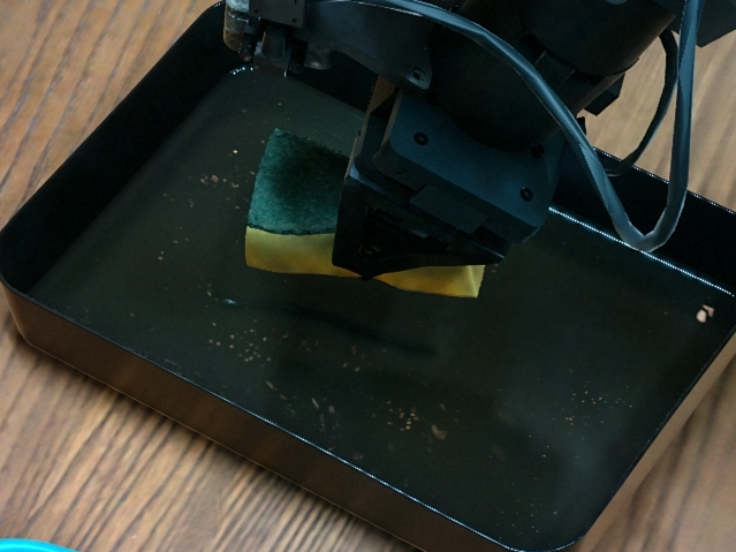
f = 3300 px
The z-distance from the camera to the spot at <309, 57> is 1.2 m.
The spot at <558, 302> lies at roughly 1.3 m from the camera.
The photo places the spot at <162, 519> at a depth of 1.3 m.
